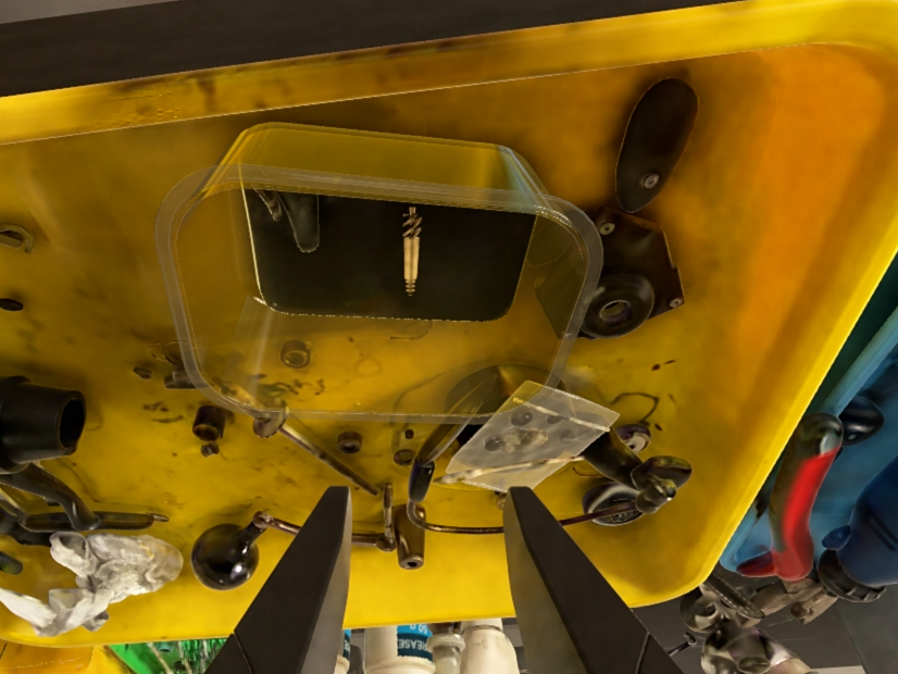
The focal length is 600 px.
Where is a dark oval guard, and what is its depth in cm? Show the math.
Pixel: (663, 114)
Edges: (628, 211), (678, 78)
Apparent size = √((678 − 628)² + (211 − 78)²) = 142 px
Real size ≈ 3.7 cm
Distance from the camera = focal length × real size / apparent size = 600 × 3.7 / 142 = 15.6 cm
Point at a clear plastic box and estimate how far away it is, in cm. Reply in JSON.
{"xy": [313, 322], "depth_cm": 20.7}
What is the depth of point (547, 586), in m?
0.09
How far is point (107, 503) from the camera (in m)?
0.30
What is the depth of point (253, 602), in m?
0.09
